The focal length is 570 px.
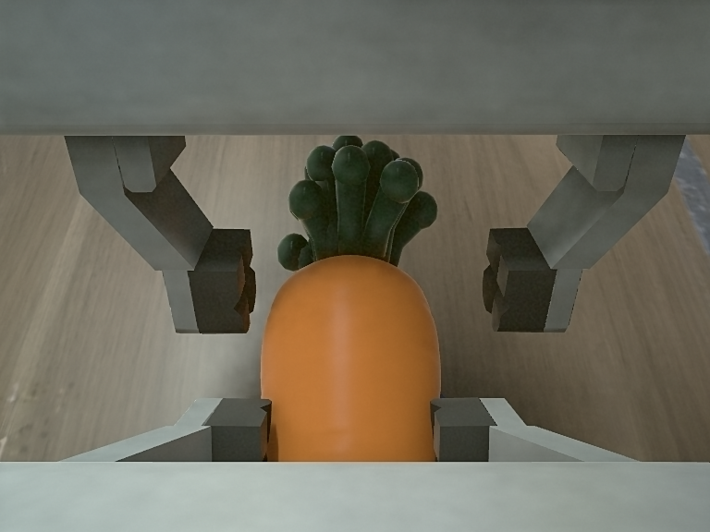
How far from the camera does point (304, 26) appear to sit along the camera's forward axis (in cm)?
7.8

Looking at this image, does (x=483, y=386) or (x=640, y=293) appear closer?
(x=483, y=386)

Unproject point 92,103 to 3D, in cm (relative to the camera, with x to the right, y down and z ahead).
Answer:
(-3.9, -2.4, 8.4)

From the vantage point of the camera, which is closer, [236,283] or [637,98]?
[637,98]

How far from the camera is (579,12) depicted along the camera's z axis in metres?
0.078

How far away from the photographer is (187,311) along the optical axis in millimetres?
115

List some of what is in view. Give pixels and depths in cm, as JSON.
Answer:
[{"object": "orange toy carrot", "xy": [369, 334], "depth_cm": 10.4}]

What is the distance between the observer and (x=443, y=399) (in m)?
0.107

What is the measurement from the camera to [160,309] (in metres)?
0.288

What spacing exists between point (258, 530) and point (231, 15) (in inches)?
2.53

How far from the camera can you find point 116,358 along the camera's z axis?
27.3cm

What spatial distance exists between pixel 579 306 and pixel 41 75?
267 millimetres

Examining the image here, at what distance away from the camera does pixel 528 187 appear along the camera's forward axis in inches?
13.22

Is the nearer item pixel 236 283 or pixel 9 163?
pixel 236 283

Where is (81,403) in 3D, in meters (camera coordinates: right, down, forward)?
(-0.125, 0.063, 0.260)

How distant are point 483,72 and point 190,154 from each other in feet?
0.974

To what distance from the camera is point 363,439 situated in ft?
0.315
